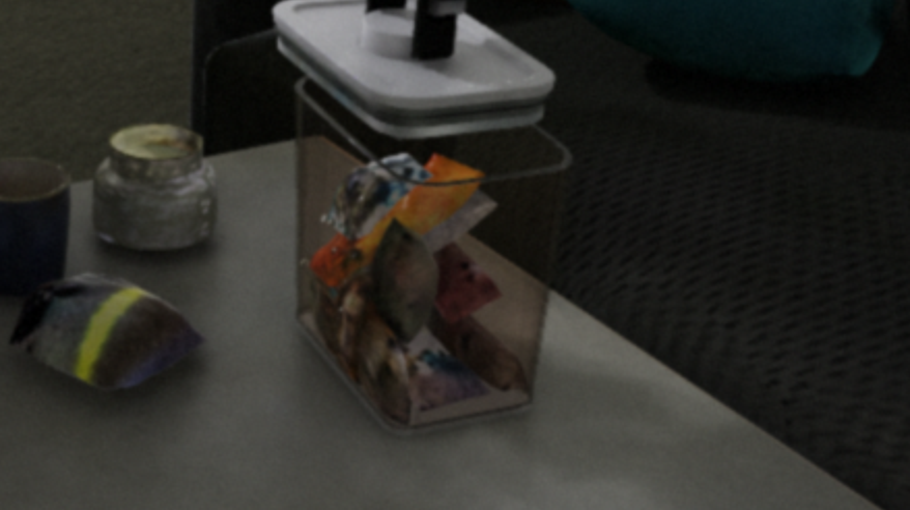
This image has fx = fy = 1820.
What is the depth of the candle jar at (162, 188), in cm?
114.5
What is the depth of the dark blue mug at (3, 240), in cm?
112.2
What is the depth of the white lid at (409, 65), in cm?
97.1
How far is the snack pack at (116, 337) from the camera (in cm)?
100.9
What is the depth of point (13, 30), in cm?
280.3
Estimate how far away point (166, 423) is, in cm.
95.8
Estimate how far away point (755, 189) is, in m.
1.333
